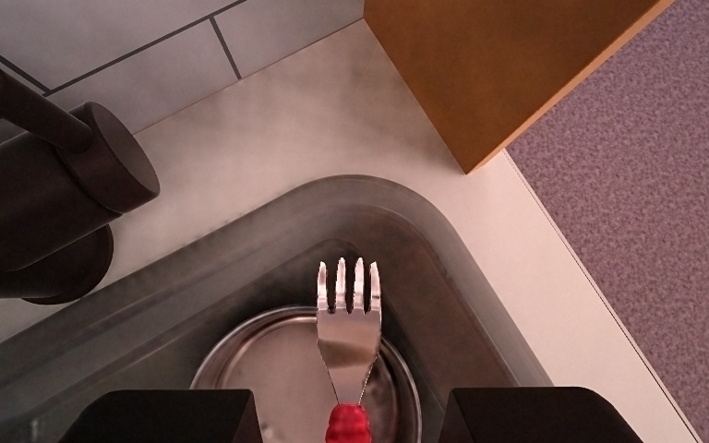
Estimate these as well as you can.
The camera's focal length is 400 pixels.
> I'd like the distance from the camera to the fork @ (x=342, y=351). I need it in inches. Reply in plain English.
I'd estimate 6.0 inches.
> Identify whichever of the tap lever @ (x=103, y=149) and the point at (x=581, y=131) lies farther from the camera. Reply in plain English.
The farther one is the point at (x=581, y=131).
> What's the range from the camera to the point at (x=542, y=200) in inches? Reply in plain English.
Depth: 32.2 inches.
